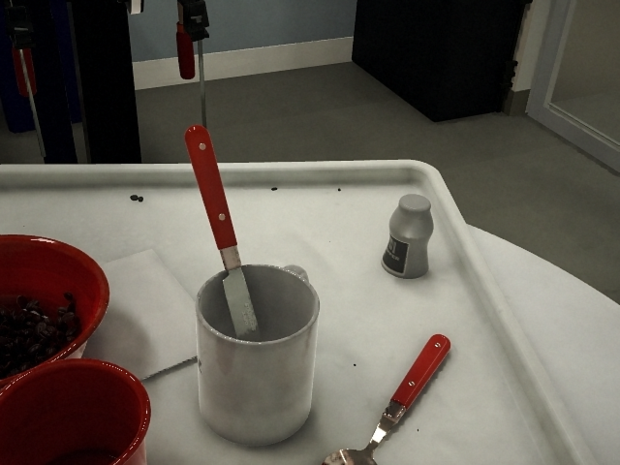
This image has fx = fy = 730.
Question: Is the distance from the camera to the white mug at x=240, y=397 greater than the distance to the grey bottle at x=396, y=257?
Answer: no

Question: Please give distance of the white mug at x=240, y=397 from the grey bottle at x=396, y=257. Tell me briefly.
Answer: Looks like 23.7 cm.

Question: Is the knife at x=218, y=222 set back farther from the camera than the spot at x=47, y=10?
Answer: no

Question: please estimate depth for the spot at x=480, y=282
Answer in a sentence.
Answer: The spot at x=480, y=282 sits about 63.0 cm away.

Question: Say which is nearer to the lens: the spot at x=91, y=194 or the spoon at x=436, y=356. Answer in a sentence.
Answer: The closer one is the spoon at x=436, y=356.

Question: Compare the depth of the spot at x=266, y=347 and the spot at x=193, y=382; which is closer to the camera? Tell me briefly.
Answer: Looks like the spot at x=266, y=347.

